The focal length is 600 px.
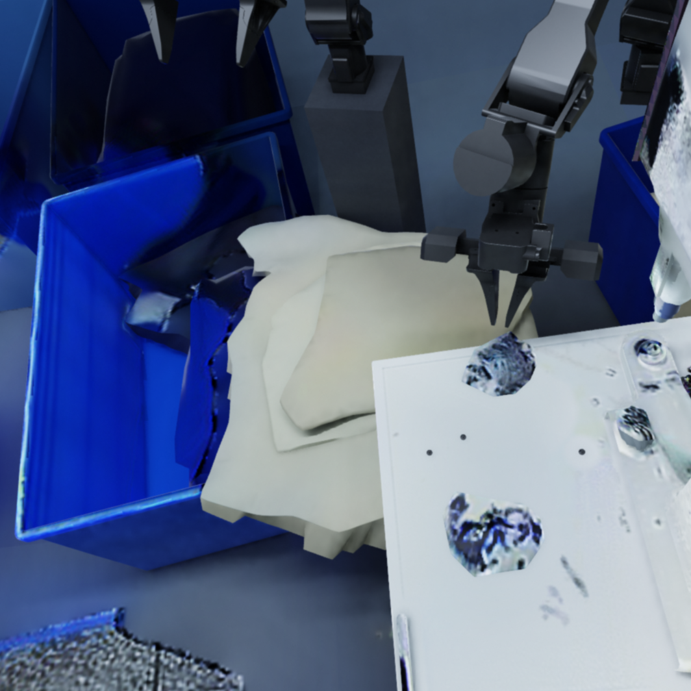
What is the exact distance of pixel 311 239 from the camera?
3.989 ft

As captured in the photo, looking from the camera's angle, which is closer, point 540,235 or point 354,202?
point 540,235

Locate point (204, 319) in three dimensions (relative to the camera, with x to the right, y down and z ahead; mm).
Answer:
(-302, -55, 1295)

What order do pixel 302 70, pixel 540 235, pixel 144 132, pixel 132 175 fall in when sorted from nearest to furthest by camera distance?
pixel 540 235
pixel 132 175
pixel 144 132
pixel 302 70

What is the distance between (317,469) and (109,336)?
0.899 meters

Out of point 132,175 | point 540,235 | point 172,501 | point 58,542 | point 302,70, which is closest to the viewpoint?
point 540,235

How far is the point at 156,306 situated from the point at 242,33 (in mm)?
1124

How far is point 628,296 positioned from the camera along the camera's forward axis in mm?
1404

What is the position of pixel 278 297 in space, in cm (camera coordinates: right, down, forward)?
(-12.5, -9.0, 112.3)

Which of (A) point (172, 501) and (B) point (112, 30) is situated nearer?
(A) point (172, 501)

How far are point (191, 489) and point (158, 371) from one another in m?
0.772

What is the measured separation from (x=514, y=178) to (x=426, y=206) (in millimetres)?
1352

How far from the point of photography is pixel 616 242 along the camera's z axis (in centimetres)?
137.8

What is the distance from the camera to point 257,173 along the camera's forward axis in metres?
1.536

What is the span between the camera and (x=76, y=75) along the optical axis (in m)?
1.852

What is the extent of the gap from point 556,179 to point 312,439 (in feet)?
4.159

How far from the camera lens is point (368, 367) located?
93.4cm

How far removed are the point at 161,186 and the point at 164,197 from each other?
0.038m

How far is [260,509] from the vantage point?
3.172ft

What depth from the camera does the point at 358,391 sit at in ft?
3.043

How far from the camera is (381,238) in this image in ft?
3.765

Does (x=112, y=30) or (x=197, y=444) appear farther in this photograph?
(x=112, y=30)

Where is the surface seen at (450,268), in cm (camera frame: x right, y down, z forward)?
(17.7, -12.9, 100.4)
